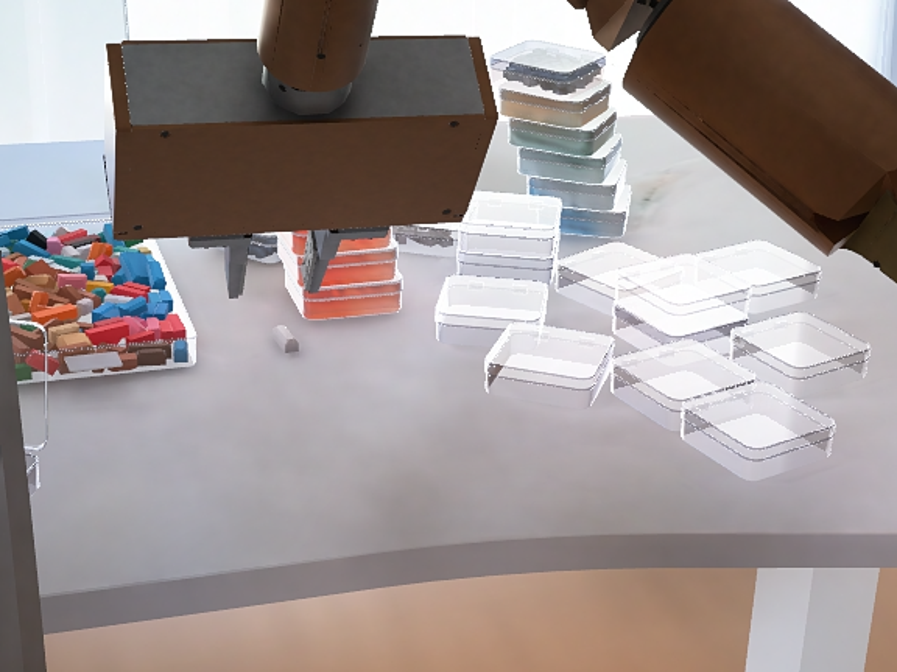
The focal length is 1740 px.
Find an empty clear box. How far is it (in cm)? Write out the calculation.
Pixel: (770, 437)
Opposite edges: (695, 447), (820, 412)
Apparent size = sqrt((820 - 695)**2 + (447 - 412)**2) = 130 px
Actual size ~ 6.2 cm
Depth = focal length * actual size / apparent size = 1740 * 6.2 / 130 = 83.0 cm
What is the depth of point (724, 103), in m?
0.576
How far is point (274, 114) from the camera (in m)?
0.701
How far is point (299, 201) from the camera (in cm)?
75.2
